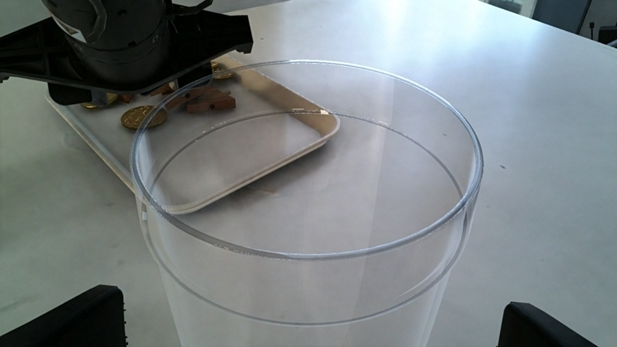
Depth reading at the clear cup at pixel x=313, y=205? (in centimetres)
18.4 centimetres

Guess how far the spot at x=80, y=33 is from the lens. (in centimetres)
22.1 centimetres

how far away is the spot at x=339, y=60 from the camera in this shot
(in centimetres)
52.2 centimetres

